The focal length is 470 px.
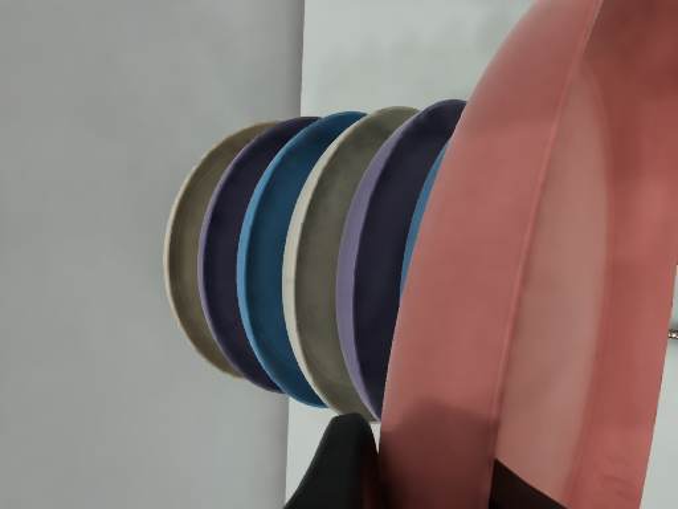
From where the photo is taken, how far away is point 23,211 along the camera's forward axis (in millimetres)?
319

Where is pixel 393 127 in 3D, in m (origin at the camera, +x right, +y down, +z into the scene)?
(0.035, -0.082, 0.305)

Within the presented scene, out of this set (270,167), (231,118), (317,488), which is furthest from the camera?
(231,118)

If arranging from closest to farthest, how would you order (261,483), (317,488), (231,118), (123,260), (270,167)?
(317,488) → (270,167) → (123,260) → (231,118) → (261,483)

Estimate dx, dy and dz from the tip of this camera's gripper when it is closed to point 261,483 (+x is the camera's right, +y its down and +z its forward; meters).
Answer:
(-0.102, 0.238, 0.484)

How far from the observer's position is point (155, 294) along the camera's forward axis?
41.0 centimetres

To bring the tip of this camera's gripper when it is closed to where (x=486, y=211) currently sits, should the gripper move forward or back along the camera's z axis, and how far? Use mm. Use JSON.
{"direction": "back", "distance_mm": 28}

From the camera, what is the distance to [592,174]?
159 millimetres

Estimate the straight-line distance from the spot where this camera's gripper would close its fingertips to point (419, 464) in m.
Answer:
0.031

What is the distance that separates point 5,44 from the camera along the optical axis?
0.971 feet

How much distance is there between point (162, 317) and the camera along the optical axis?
41.9 centimetres

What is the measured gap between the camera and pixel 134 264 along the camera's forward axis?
15.33 inches

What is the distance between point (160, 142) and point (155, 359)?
0.621ft

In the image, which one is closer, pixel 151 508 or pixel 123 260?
pixel 123 260

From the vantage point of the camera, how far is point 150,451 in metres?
0.432

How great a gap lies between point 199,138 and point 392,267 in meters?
0.242

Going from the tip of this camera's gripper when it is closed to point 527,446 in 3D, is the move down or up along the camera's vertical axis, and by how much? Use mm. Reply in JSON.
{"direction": "down", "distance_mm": 18}

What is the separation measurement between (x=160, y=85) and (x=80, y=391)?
25.1 cm

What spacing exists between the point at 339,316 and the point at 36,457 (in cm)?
28.9

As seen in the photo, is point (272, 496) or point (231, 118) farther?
point (272, 496)

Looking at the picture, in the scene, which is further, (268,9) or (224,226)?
(268,9)

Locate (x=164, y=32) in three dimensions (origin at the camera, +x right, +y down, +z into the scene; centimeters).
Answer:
(-13.9, -17.7, 37.7)

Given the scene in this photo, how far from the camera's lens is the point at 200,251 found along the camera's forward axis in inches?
10.76

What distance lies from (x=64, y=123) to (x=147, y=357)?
20.1 cm

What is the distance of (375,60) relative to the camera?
0.413 meters

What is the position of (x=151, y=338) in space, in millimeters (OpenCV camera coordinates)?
(-164, 74, 414)

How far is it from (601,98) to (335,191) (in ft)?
0.504
